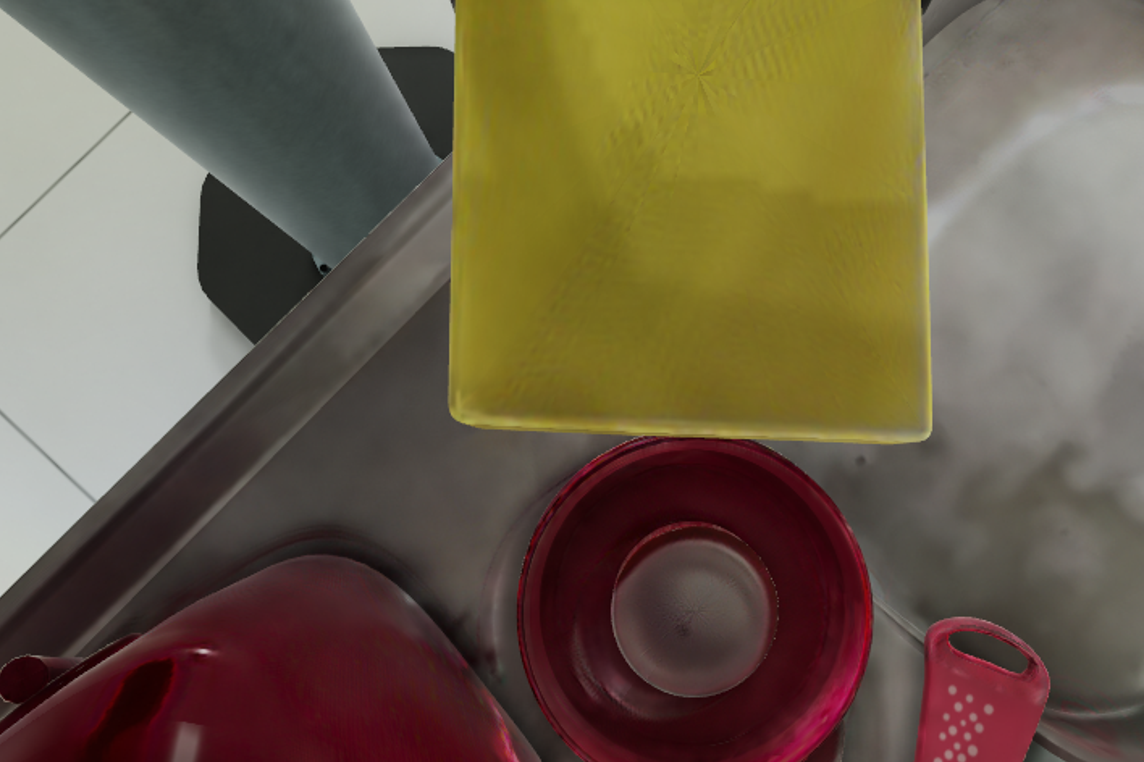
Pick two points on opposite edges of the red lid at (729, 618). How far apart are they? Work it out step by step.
Actual size ≈ 12.9 cm
Opposite edges: (517, 616), (873, 621)
Size in the image = √((873 - 517)² + (621 - 616)²) = 356 px
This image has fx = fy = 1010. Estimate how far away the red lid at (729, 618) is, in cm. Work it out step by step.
Distance from the camera = focal length × actual size / size in the image = 1010 × 12.9 / 356 = 36.6 cm
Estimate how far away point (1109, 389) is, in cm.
51.1
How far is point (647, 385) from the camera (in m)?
0.15
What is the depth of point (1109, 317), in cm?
51.6
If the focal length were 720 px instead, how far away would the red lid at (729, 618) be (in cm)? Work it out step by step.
Distance from the camera = focal length × actual size / size in the image = 720 × 12.9 / 356 = 26.1 cm
